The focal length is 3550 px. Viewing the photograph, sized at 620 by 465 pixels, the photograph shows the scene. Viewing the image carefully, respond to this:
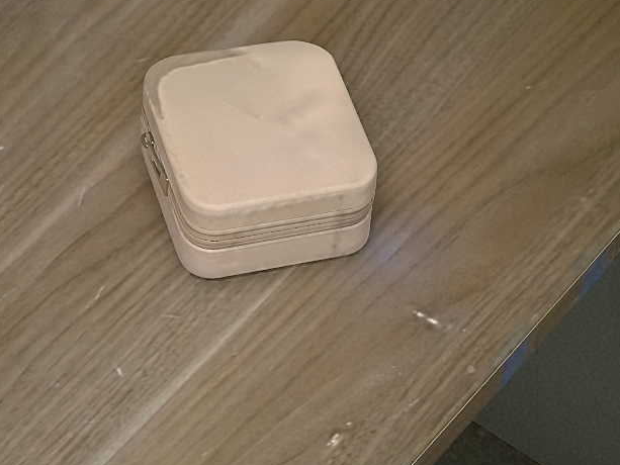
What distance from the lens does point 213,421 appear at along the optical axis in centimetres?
163.2

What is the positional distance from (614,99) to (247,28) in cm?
18.7

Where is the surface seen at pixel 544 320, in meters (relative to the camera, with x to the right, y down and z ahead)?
(0.112, 0.042, 1.689)

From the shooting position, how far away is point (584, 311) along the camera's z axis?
8.253 ft

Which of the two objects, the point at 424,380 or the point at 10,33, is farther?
the point at 10,33

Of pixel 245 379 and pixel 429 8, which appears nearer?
pixel 245 379

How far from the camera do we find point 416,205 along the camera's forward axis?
172.1 centimetres

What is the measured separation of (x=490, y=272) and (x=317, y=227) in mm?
89

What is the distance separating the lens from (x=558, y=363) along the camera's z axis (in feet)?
8.436

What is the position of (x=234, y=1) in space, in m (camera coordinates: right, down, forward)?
(-0.038, -0.117, 1.798)

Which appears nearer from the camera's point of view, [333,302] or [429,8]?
[333,302]

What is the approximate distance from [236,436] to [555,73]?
280 mm

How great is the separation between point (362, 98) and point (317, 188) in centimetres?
11.9

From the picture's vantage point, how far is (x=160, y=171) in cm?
168.0

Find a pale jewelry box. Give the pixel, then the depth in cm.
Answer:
(230, 192), 164.9 cm

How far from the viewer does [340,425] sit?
163.6 cm

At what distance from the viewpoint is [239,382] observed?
1.647 meters

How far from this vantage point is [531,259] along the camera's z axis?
1.705 meters
